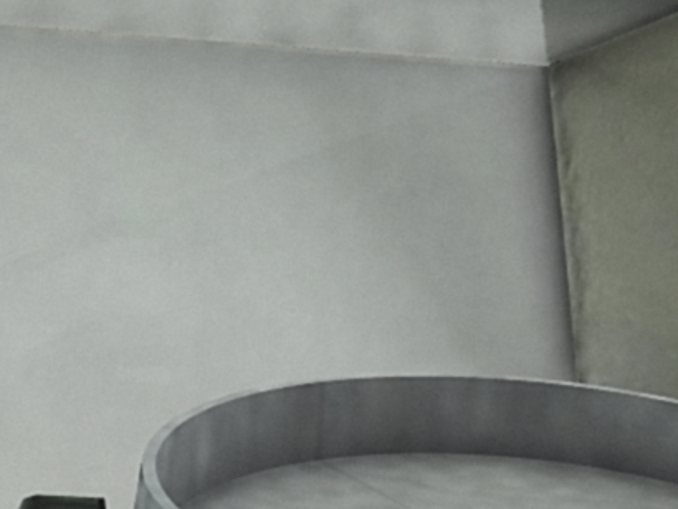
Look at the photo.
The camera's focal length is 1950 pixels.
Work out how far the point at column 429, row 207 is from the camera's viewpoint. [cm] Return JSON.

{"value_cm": 45.6}

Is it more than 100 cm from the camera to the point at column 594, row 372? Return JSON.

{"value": false}

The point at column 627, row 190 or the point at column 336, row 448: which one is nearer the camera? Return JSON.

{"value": "point at column 336, row 448"}

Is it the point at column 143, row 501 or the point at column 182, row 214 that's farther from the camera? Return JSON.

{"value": "point at column 182, row 214"}

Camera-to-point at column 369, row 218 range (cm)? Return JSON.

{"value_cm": 44.6}

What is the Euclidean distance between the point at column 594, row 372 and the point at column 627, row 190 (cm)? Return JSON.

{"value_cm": 4.4}

